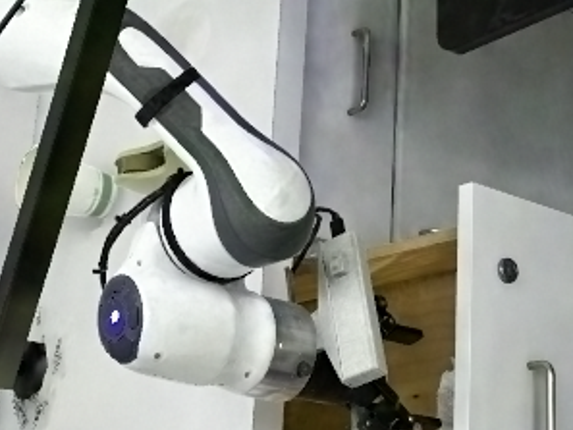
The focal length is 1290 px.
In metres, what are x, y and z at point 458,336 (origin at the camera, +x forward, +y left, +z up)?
(1.173, -0.156, -0.110)

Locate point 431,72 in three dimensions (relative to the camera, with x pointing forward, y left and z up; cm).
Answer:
(160.3, -18.1, 17.9)

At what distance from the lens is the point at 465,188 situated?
1.207m

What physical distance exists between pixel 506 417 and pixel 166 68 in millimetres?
444

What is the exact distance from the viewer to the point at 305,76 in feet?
4.835

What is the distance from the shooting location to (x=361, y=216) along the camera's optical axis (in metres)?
1.486

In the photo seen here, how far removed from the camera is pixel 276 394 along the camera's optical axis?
3.645 ft

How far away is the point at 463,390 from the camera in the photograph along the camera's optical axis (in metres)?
1.153

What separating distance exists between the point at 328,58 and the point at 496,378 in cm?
48.8

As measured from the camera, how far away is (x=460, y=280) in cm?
118.6

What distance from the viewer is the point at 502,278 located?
47.16 inches

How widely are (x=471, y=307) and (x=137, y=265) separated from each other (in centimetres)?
31.2

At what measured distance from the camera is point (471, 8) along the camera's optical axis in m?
1.253

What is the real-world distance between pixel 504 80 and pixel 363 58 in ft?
0.889

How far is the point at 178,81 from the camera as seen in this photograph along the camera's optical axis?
40.37 inches

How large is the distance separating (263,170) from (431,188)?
0.573 m

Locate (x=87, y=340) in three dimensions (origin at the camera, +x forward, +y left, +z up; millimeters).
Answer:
(1621, 248, -156)
